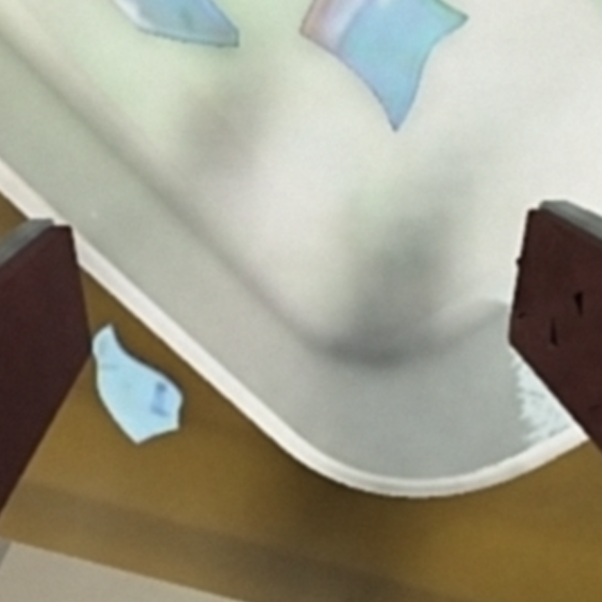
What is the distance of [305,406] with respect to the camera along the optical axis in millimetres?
165

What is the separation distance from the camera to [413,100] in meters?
0.165

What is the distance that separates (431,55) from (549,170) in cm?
5.7

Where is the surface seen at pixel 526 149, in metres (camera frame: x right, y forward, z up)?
(0.072, 0.179, 0.052)

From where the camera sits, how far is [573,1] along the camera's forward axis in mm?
159

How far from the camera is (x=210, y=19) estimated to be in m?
0.149

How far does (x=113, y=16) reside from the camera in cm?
14.9

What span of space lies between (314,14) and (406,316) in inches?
4.38

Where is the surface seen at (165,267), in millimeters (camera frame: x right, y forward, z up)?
(-40, 144, 11)

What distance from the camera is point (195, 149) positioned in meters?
0.169

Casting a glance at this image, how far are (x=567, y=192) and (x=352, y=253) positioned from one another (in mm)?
74

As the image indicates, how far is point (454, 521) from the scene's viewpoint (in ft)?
0.855

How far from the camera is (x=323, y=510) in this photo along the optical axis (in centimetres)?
25.3

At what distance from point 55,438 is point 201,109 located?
15.9 cm

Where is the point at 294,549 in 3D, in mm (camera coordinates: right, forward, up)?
(-7, 264, -117)

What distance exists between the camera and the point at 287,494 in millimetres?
248
